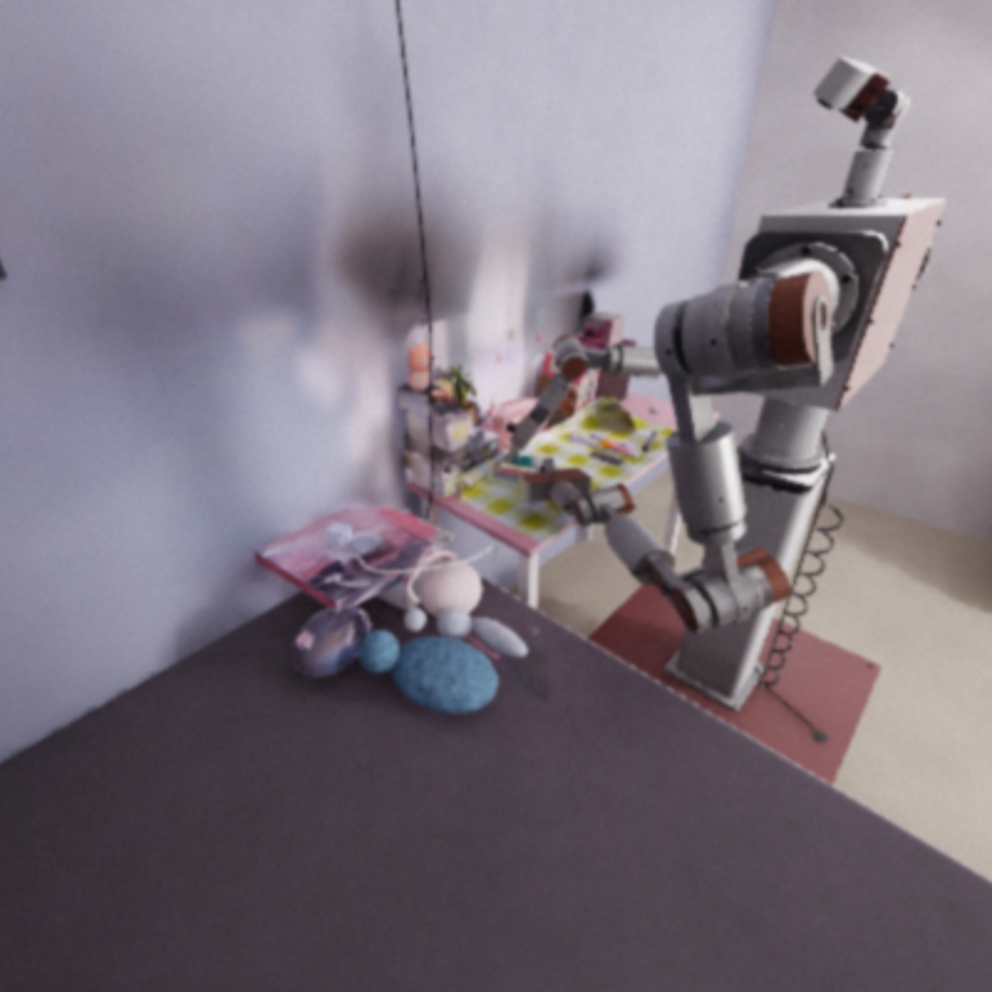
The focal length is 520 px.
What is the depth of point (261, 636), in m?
1.146
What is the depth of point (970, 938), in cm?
63.7
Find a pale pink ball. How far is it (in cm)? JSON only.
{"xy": [467, 591], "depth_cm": 109.7}
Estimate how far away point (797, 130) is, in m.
2.043
